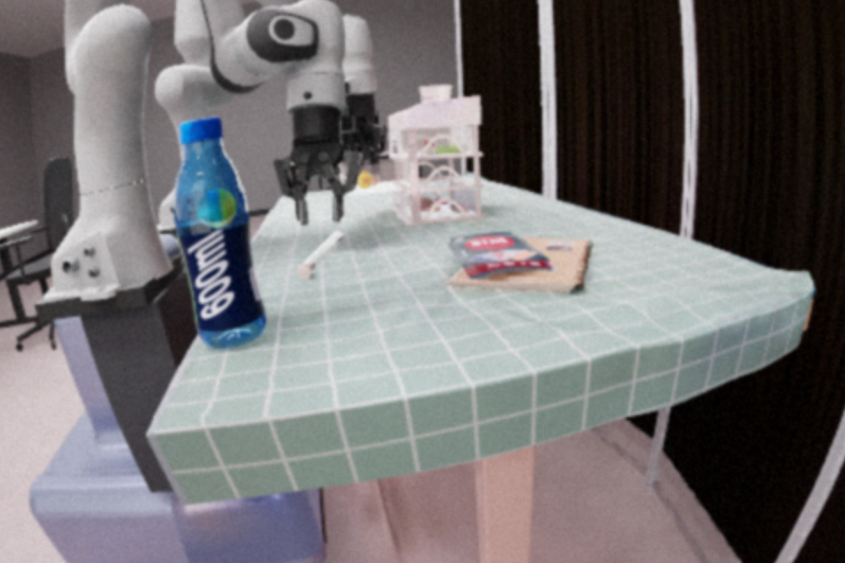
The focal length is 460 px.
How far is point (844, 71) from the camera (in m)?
0.44
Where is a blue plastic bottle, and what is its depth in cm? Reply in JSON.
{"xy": [220, 245], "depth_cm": 35.5}
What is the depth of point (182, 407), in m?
0.29
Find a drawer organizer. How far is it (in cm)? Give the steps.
Position in the image: (430, 141)
Edge pixels: (410, 107), (415, 224)
Size in the image = √((415 - 410)² + (224 - 107)²) = 117 px
Physical size ≈ 22.3 cm
Depth = focal length · physical size / size in the image = 460 · 22.3 / 117 = 87.7 cm
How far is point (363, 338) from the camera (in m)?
0.41
